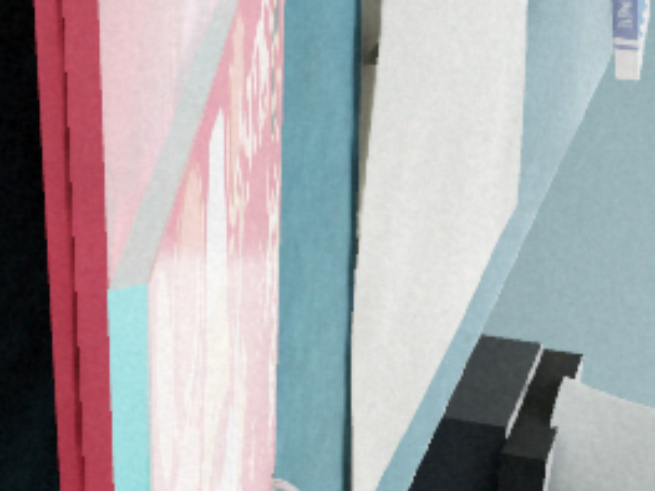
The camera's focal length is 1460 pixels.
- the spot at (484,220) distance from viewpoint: 63.7 centimetres
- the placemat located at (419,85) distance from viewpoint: 46.2 centimetres
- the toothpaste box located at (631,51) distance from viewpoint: 119.0 centimetres
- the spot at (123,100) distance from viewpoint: 10.0 centimetres
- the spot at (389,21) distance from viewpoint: 40.2 centimetres
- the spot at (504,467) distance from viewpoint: 86.5 centimetres
